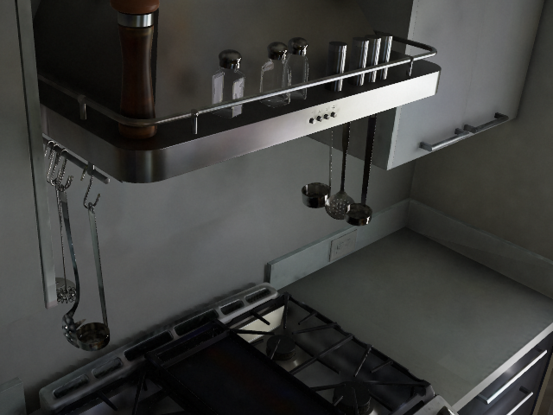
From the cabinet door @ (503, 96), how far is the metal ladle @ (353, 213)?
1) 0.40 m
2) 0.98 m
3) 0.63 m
3
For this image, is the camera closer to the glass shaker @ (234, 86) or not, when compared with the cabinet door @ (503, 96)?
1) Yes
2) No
1
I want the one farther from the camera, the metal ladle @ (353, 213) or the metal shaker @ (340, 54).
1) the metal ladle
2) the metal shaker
1
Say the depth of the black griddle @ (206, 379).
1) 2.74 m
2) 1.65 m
2
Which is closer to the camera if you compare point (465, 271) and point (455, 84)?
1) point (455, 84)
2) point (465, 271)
1
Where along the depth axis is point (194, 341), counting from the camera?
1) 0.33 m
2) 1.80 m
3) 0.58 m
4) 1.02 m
2
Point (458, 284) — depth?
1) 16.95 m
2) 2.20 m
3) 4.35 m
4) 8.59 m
2
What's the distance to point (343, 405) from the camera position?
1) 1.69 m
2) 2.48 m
1
